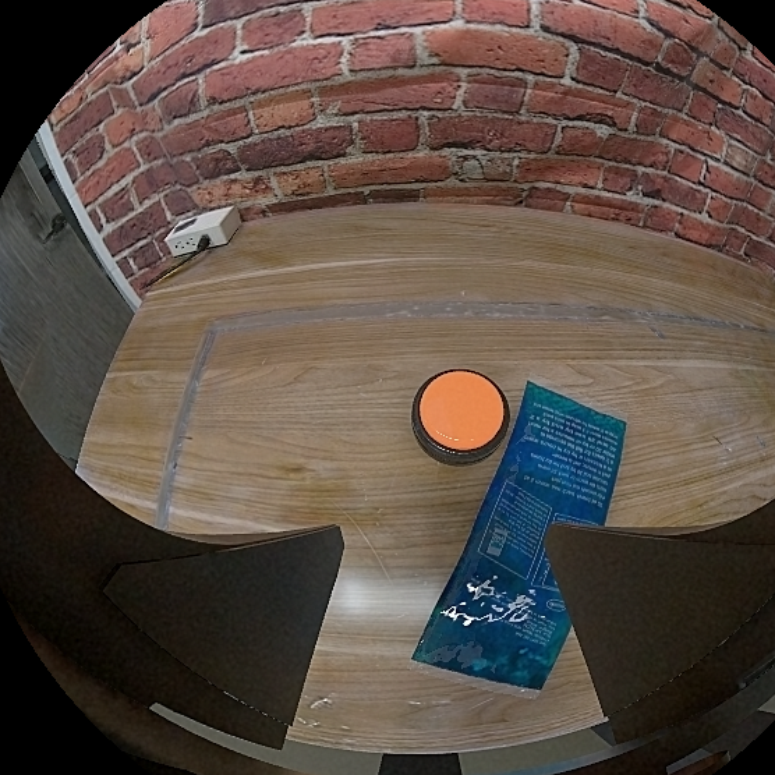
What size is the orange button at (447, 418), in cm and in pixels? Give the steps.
Physical size ~ 8.6 cm
Endpoints: (411, 418), (509, 418)
Apparent size = 509 - 411 = 98 px
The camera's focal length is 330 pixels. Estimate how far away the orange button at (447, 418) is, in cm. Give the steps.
Distance from the camera = focal length * physical size / apparent size = 330 * 8.6 / 98 = 29.0 cm
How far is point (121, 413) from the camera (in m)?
0.300
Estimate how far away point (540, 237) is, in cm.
46.3
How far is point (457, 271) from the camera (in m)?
0.413
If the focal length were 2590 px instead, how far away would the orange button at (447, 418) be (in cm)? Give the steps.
Distance from the camera = focal length * physical size / apparent size = 2590 * 8.6 / 98 = 227.3 cm
